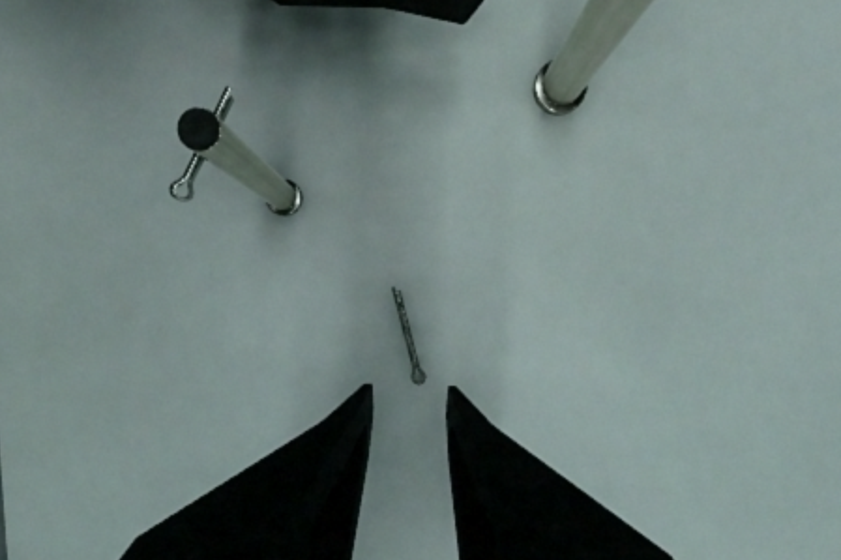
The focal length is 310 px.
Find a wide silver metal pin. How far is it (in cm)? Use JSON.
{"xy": [598, 27], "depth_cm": 11.0}
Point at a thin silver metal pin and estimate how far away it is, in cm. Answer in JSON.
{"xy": [227, 147], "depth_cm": 9.8}
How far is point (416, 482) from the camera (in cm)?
16.3
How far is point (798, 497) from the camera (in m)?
0.162
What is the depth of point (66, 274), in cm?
16.0
